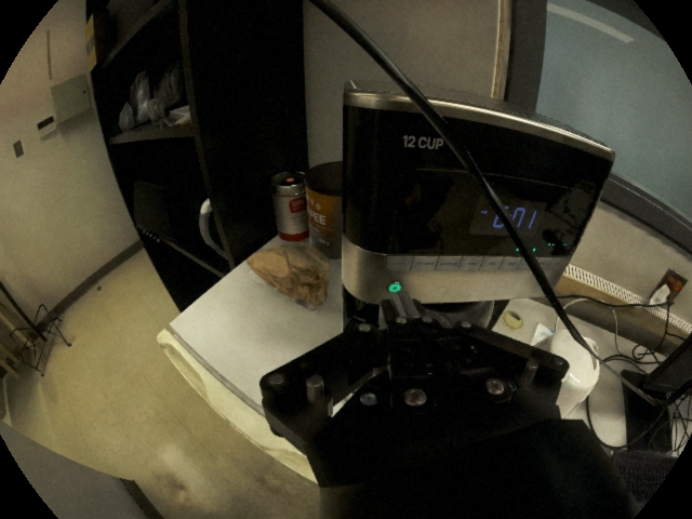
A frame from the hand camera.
Checking: how far is the brown paper bag near (306, 266) from the white cabinet near (204, 374)? Tell me briefly.
Looks like 10.0 inches.
Estimate, in the real 3D scene, the distance from the point at (205, 118) to the point at (629, 231). Tell me briefly.
Approximately 38.7 inches.
camera to the point at (198, 190) distance pls
Tell me briefly.
Estimated at 42.0 inches.
distance camera the brown paper bag near (306, 266)
Answer in a sentence.
The depth is 18.2 inches.
Say which is more distant from the camera: the point at (368, 160) or the white cabinet near (204, 374). Tell me briefly.
Farther: the white cabinet near (204, 374)
Between the point at (205, 118) and the point at (318, 371), which is further from where the shot was taken? Tell me briefly.
Looks like the point at (205, 118).
does the point at (435, 104) sit further than 7.8 inches away from the lens
True or false?
false
For this image, determine the depth of the point at (416, 373). Tell me briefly.
3.0 inches.
